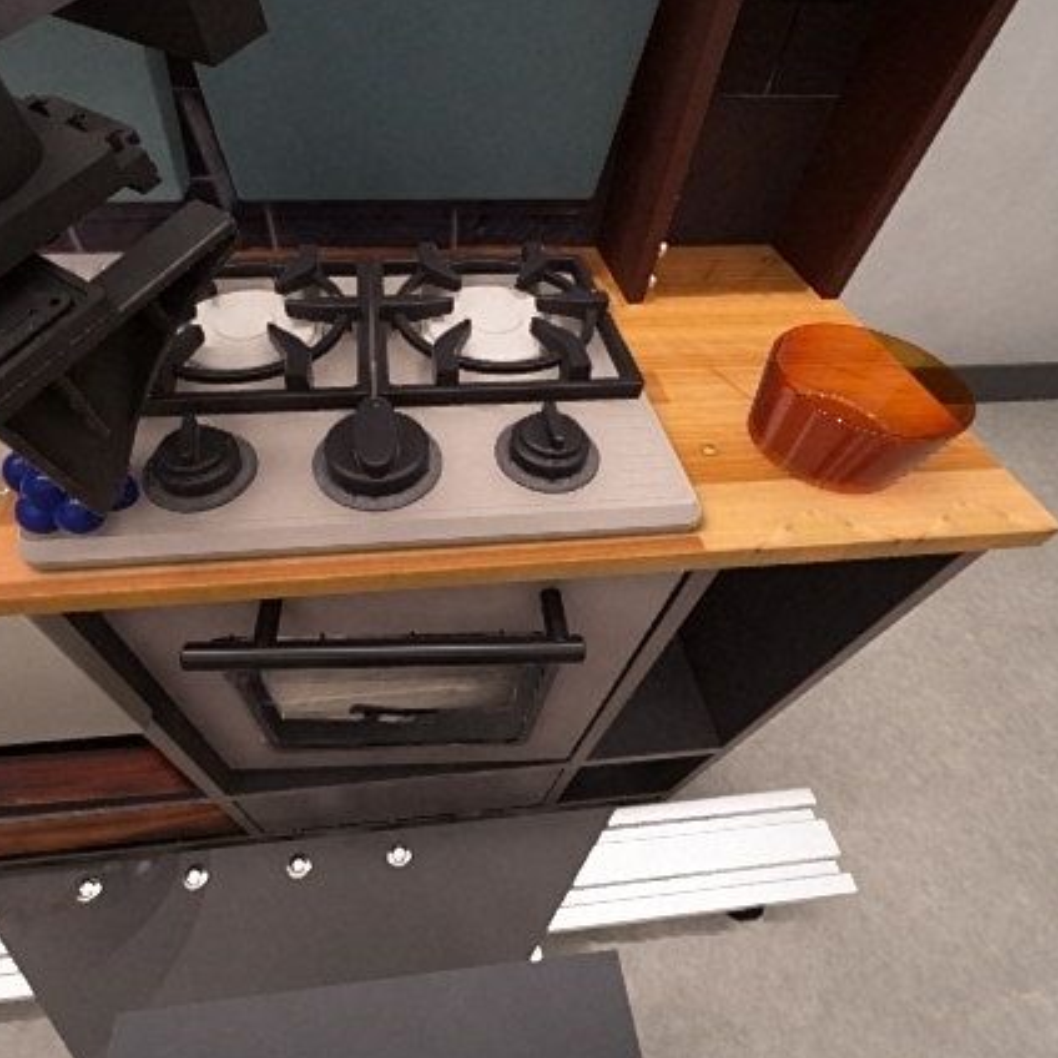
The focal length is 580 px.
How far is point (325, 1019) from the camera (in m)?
0.16
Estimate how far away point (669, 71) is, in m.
0.33
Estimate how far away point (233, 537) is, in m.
0.25
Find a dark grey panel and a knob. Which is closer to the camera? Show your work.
Dark grey panel: at (295, 817), depth ≈ 61.4 cm
Knob: at (375, 452), depth ≈ 25.3 cm
Depths: 25.3 < 61.4
Closer: knob
